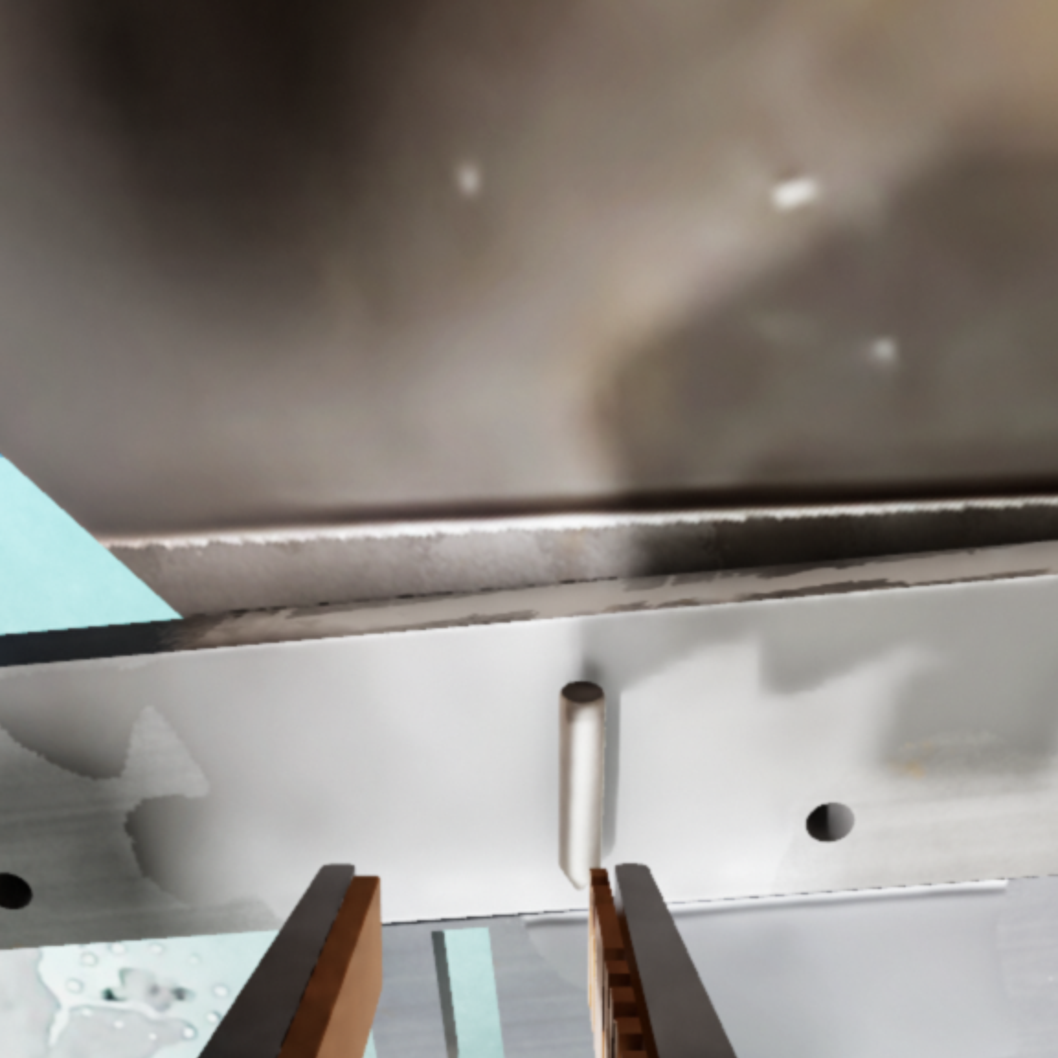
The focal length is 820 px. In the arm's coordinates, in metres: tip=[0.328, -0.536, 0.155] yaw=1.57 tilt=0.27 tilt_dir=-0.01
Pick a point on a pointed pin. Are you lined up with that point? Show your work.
Pointed pin: at (588, 722)
Where the gripper would land: (499, 684)
Offset right in the picture ≈ 0.016 m
Offset up in the picture ≈ -0.003 m
Picture right, in the arm's axes = (cos(yaw), sin(yaw)) = (cos(1.57), sin(1.57)) = (0.001, 1.000)
Picture up, in the arm's axes = (-sin(yaw), cos(yaw)) = (-1.000, 0.001)
Move = offset right × picture right + offset up × picture up = 0.016 × (0.001, 1.000) + (-0.003) × (-1.000, 0.001) = (0.003, 0.016) m
Target = tip + move = (0.328, -0.536) + (0.003, 0.016) = (0.331, -0.520) m
Length of the move = √(0.003² + 0.016²) = 0.016 m
Lined up (within 0.02 m)? 0.016 < 0.02, so yes
